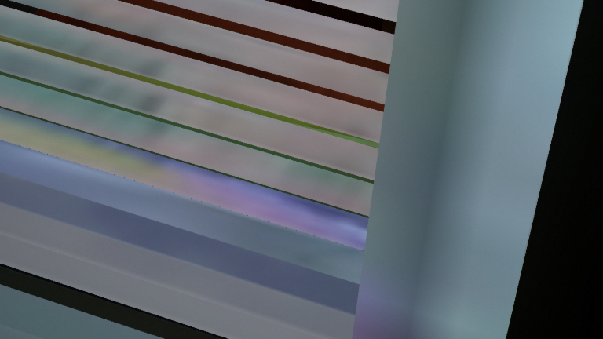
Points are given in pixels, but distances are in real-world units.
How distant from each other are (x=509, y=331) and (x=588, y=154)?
0.114 metres

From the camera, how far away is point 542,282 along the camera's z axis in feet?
2.181

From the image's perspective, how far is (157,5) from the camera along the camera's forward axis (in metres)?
0.793

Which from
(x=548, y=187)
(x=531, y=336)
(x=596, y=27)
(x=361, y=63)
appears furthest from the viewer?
(x=361, y=63)

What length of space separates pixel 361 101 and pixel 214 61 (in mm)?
84

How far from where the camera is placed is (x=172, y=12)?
0.787 meters

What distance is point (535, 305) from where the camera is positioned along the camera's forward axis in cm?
67.3

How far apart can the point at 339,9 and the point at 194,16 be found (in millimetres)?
616

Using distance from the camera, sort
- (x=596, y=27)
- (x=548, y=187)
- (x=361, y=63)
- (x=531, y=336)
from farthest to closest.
(x=361, y=63)
(x=531, y=336)
(x=548, y=187)
(x=596, y=27)

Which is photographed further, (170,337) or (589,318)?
(170,337)

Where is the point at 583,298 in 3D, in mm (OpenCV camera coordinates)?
(134, 61, 661)

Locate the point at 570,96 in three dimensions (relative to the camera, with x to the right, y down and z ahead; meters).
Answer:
(0.117, -0.032, 0.607)

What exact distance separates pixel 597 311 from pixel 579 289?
0.015 metres

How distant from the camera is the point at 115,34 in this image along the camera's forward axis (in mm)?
771

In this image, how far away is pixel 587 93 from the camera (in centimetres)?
60.3

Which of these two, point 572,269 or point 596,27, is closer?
point 596,27

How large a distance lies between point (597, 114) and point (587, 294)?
9.9 cm

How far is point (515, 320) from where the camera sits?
68.3 cm

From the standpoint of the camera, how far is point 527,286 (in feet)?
2.195

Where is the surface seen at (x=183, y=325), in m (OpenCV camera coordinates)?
(-0.068, 0.090, 0.807)

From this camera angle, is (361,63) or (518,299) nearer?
(518,299)

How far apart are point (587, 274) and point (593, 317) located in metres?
0.025

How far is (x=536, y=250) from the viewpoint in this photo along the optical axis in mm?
656
